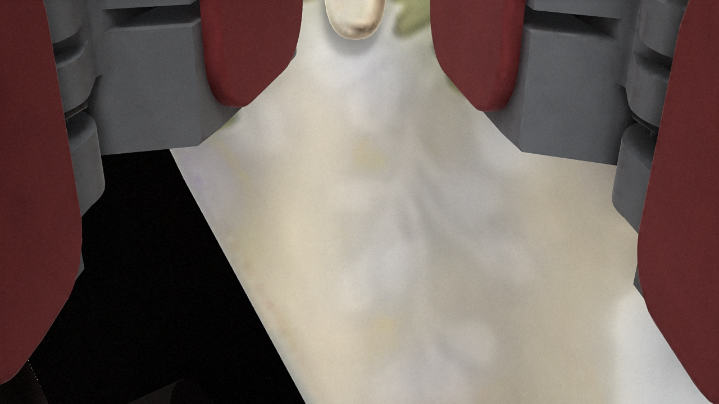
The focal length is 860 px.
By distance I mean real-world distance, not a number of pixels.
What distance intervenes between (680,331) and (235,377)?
778mm

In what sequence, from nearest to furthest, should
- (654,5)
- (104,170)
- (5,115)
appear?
(5,115) → (654,5) → (104,170)

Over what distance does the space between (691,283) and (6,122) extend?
54mm

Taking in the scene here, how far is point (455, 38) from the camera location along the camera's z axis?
0.398ft

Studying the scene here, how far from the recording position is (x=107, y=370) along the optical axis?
32.16 inches

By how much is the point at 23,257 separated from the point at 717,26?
0.055 metres

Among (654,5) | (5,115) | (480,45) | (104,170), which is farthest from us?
(104,170)

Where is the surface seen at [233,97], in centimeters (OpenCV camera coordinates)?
(-1.6, -1.4, 11.1)

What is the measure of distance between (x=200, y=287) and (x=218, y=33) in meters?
0.732

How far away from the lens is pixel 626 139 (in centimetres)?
9.8

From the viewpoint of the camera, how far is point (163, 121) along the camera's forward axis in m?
0.107

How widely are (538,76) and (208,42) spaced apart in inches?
1.59

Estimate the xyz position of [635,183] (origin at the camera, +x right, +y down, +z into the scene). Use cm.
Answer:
(3.0, -0.2, 9.5)

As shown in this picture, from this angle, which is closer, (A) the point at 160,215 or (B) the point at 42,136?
(B) the point at 42,136

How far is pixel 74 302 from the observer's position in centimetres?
81.6

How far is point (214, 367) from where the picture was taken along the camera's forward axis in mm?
818

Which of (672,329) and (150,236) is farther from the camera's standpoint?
(150,236)

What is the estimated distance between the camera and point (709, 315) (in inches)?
2.56

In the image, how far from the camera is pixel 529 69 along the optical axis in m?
0.104

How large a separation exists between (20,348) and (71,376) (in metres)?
0.803

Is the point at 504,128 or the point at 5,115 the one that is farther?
the point at 504,128

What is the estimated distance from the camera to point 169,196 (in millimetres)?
816

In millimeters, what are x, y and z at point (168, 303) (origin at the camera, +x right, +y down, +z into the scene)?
(-182, 97, 817)
